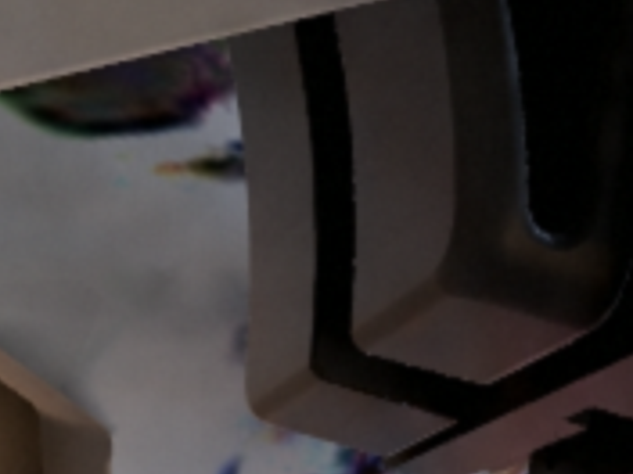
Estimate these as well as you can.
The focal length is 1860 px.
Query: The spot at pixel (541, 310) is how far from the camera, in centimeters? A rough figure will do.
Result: 11
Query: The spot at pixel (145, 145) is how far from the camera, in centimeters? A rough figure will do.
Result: 20
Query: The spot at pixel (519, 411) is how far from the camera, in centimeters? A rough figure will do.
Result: 12
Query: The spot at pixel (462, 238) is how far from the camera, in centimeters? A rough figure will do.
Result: 10
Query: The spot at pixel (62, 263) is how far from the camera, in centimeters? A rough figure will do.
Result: 19
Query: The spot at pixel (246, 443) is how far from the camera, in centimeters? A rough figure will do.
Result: 20
